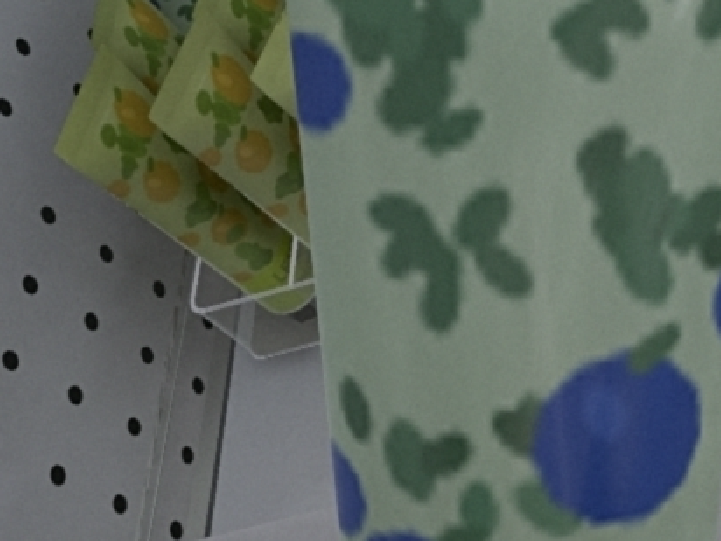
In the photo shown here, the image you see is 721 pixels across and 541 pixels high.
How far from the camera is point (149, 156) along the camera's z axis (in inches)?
13.93

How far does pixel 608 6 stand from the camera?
0.080 metres

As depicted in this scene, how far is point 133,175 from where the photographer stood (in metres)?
0.351

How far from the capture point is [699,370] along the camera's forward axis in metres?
0.086

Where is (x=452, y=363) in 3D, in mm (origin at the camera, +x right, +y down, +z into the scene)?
(6, 6, 85)

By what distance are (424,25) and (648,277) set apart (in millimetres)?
23

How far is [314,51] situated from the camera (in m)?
0.085

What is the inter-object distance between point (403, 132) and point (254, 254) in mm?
305

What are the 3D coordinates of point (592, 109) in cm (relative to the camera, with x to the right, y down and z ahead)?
(1.5, -1.1, 8.1)

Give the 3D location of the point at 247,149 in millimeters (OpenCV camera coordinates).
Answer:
(-30, -33, 341)

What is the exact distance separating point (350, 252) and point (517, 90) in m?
0.016

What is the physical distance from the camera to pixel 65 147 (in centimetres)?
33.6

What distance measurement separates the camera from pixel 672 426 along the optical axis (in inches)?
3.40

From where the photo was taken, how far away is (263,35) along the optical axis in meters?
0.351

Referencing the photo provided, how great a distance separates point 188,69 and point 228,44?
0.053 feet

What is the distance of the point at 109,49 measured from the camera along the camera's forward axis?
356mm
